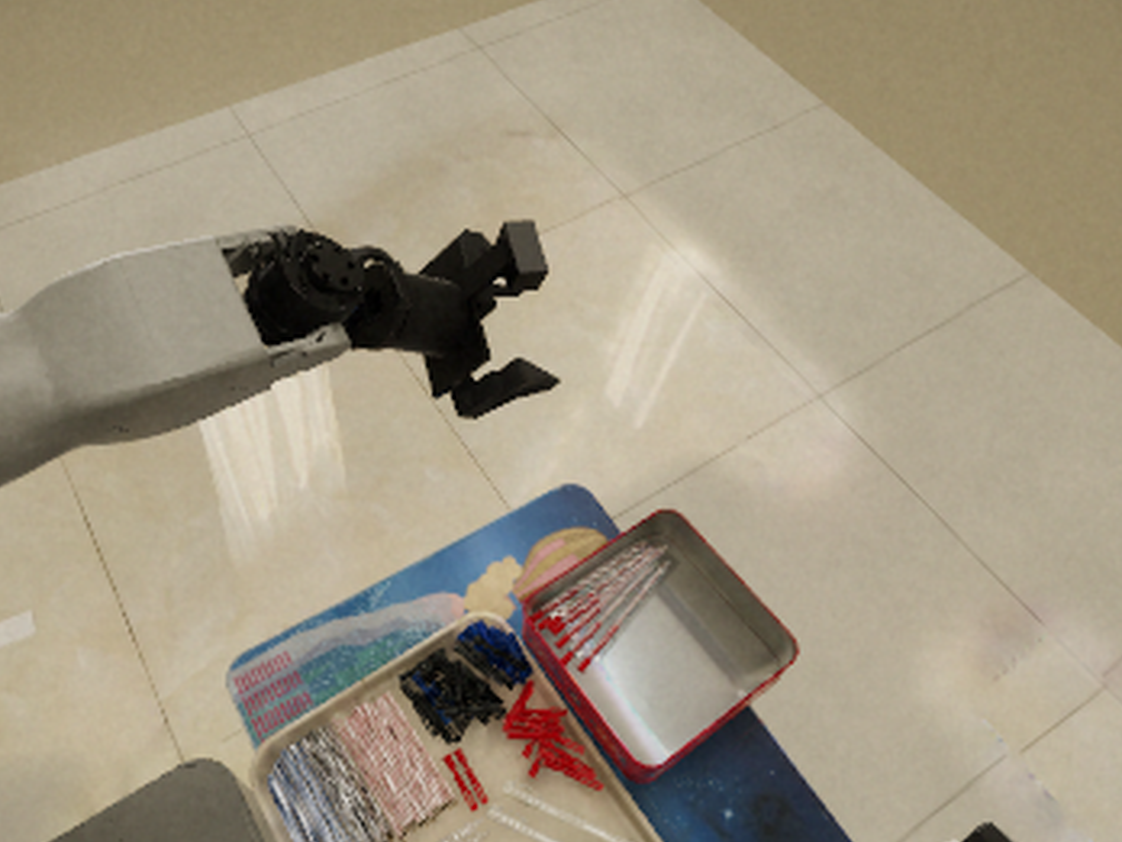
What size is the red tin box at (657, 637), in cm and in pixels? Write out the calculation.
Physical span ≈ 19.5 cm
Edge pixels: (593, 552), (723, 725)
Apparent span = √((723 - 593)² + (725 - 552)²) = 216 px
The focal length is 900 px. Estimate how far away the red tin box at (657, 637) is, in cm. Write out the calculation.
Distance = focal length × physical span / apparent span = 900 × 19.5 / 216 = 81.2 cm
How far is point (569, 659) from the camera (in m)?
0.864
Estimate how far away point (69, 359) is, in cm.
51.2
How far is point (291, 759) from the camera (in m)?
0.815
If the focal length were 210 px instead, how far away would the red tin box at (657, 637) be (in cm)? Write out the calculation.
Distance = focal length × physical span / apparent span = 210 × 19.5 / 216 = 19.0 cm
